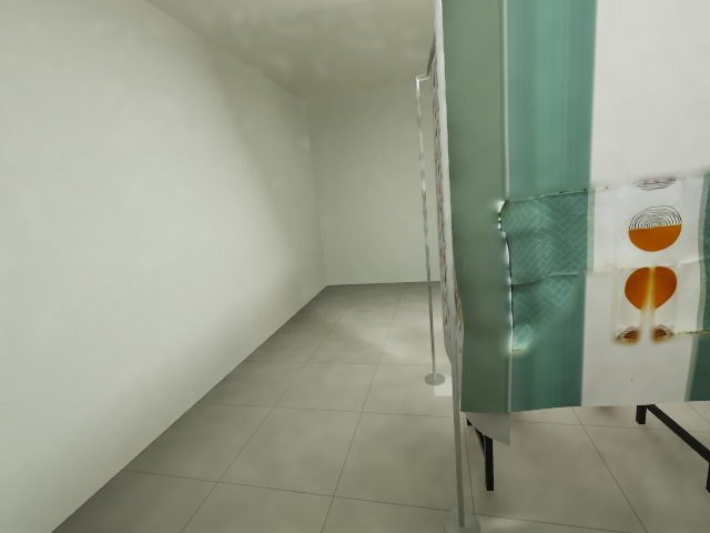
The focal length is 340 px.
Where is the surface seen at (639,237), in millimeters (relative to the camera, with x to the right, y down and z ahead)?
(932, -96, 1108)

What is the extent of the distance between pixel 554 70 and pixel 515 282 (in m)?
0.664

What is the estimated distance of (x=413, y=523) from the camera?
136.2 cm

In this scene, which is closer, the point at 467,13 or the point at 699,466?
the point at 467,13

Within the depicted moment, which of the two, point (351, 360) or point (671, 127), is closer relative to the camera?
point (671, 127)

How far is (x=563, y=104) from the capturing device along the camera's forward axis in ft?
3.422

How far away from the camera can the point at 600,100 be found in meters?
1.036

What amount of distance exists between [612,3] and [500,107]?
40.5 cm

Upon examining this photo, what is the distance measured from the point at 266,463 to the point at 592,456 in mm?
1589

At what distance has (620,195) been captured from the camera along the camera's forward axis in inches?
42.50

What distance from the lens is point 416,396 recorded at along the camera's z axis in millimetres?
2187

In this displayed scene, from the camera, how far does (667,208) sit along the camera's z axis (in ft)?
3.529

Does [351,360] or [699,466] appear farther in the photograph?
[351,360]

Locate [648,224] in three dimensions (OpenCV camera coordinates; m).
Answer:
(0.948, -0.134, 1.093)

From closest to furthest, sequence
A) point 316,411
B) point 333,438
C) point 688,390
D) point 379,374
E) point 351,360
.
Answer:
1. point 688,390
2. point 333,438
3. point 316,411
4. point 379,374
5. point 351,360

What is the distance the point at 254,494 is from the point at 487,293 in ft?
4.590

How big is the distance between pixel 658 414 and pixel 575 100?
155.4 cm

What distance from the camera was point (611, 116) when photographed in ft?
3.418

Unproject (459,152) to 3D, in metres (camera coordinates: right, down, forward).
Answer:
(0.337, -0.366, 1.088)

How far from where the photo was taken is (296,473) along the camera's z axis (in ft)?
5.488

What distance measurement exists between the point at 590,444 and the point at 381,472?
40.88 inches

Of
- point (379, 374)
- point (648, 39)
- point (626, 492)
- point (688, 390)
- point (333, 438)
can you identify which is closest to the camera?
point (648, 39)

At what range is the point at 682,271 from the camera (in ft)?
3.645
